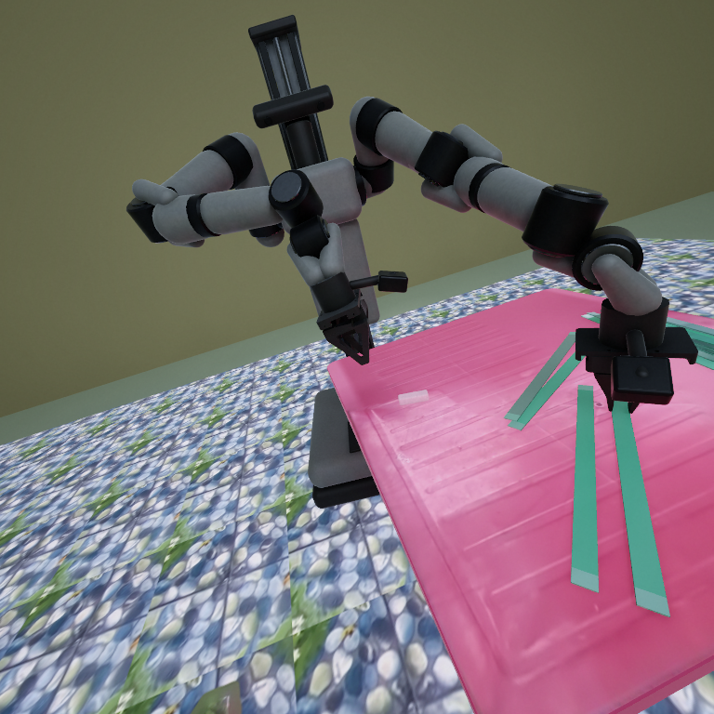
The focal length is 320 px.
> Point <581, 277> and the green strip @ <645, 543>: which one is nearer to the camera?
the green strip @ <645, 543>
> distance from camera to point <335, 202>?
73.3 centimetres
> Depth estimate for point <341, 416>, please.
109.3 centimetres
